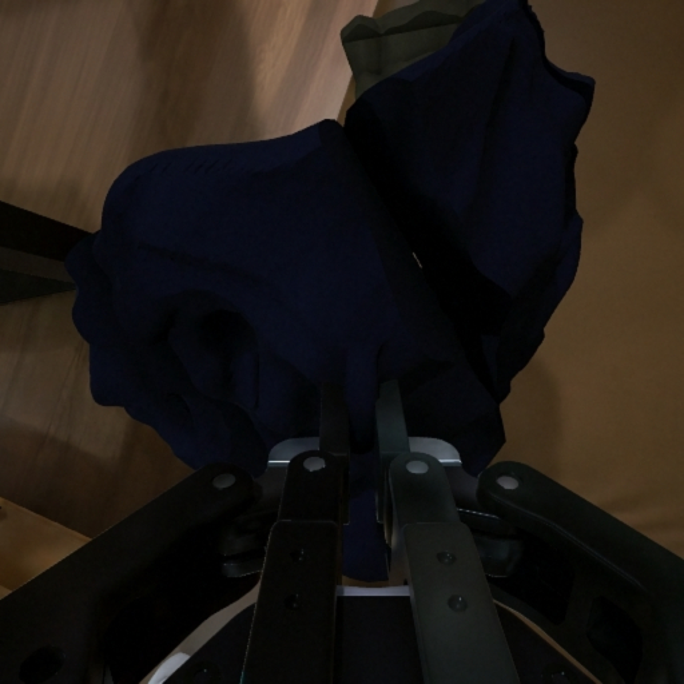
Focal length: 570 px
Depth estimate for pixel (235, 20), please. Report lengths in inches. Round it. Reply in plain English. In camera coordinates, pixel (235, 20) has a depth of 40 in.
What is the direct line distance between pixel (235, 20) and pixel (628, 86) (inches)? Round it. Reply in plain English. The direct distance between pixel (235, 20) and pixel (628, 86) works out to 30 in.
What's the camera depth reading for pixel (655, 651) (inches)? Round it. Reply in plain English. Along the camera's viewing axis, pixel (655, 651) is 3 in out.
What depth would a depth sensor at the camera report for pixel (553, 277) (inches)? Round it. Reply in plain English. Pixel (553, 277) appears at a camera distance of 9 in.
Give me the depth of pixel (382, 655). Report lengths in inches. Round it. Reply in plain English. Pixel (382, 655) has a depth from the camera of 3 in.
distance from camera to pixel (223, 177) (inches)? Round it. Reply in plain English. Seen from the camera, pixel (223, 177) lies at a depth of 6 in.
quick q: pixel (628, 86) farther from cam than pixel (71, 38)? No.
